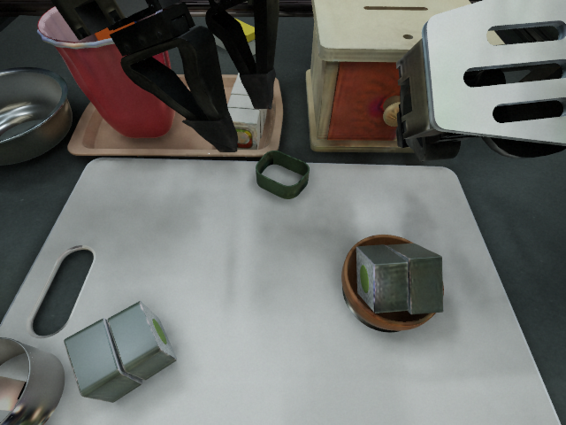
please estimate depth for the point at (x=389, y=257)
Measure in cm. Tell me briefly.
Roughly 19.5 cm.
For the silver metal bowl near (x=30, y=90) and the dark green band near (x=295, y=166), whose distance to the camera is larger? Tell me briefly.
The silver metal bowl.
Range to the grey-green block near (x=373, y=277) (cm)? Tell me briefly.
Somewhere near 18.6 cm.
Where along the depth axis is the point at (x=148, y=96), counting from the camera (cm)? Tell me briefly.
29.0 cm.
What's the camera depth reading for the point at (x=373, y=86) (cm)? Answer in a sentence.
Its depth is about 27.8 cm.
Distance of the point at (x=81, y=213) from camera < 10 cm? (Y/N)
N
